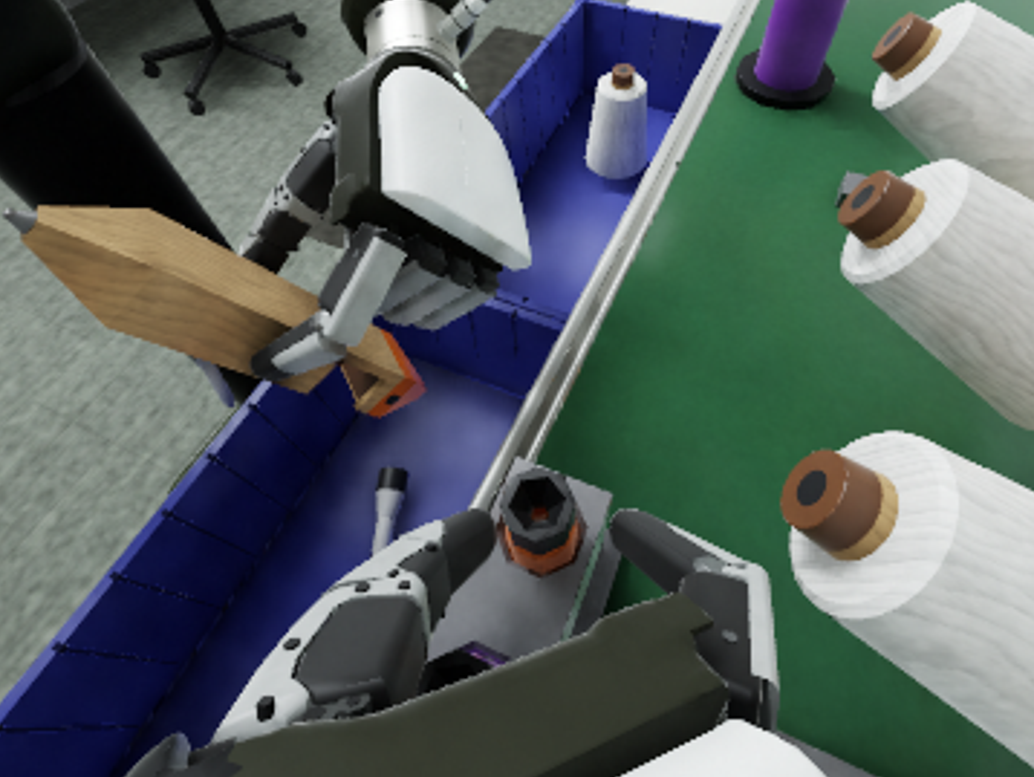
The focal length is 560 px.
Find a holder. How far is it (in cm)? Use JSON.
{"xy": [792, 41], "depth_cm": 45.4}
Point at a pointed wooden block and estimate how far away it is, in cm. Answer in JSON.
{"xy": [154, 261], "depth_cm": 20.8}
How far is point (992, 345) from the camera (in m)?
0.208
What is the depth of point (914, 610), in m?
0.134
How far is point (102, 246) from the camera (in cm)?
19.9
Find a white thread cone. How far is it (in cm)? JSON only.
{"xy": [989, 67], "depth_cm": 25.5}
